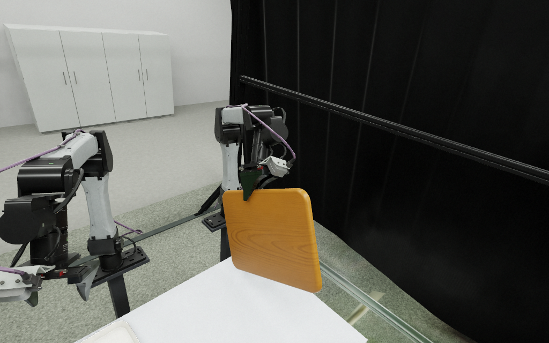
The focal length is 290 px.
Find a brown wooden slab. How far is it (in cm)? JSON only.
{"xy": [267, 242], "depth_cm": 80.8}
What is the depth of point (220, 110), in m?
1.012
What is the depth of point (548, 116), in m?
1.022
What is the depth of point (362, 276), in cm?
190.2
